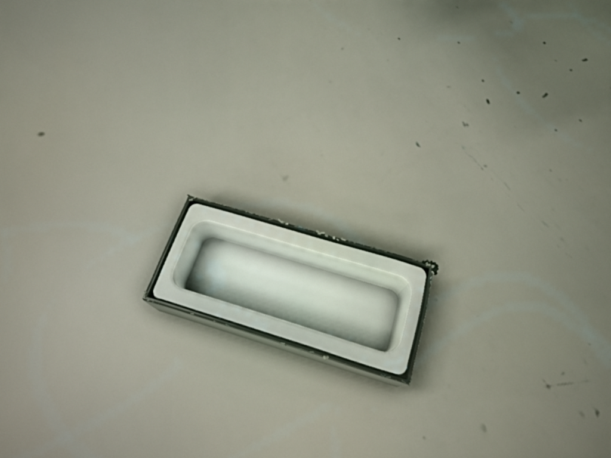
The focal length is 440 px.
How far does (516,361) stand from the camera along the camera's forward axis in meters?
0.185

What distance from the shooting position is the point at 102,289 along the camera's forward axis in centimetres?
19.4

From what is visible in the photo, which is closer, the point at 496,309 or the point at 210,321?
the point at 210,321

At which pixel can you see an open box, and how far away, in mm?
(256,292), 190 mm

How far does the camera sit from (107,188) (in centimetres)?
21.2

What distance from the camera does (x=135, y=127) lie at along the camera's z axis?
22.5cm

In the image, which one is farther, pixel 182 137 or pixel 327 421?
pixel 182 137

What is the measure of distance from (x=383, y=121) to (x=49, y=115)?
171 millimetres

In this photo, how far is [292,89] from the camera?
23.5 centimetres

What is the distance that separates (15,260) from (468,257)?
204 mm

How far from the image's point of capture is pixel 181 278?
18.5 centimetres

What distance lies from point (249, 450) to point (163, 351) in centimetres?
5.3

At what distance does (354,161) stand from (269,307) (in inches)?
3.29

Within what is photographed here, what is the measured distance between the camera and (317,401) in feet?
0.586

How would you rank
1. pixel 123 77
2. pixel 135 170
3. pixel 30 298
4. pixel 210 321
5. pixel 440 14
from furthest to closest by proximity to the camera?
pixel 440 14 > pixel 123 77 > pixel 135 170 > pixel 30 298 > pixel 210 321

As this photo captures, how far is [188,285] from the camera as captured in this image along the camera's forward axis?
19.1cm

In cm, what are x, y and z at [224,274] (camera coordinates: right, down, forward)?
(-3.5, 2.0, 19.3)

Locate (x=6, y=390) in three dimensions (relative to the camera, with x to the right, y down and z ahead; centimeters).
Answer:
(-12.0, 6.5, 17.8)
